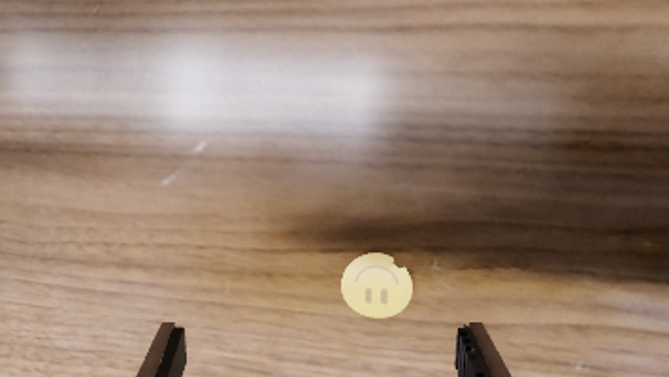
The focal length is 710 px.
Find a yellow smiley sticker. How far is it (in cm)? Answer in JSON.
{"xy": [370, 296], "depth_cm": 25.6}
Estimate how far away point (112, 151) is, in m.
0.26
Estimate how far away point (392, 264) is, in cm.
25.2
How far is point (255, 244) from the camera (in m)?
0.26
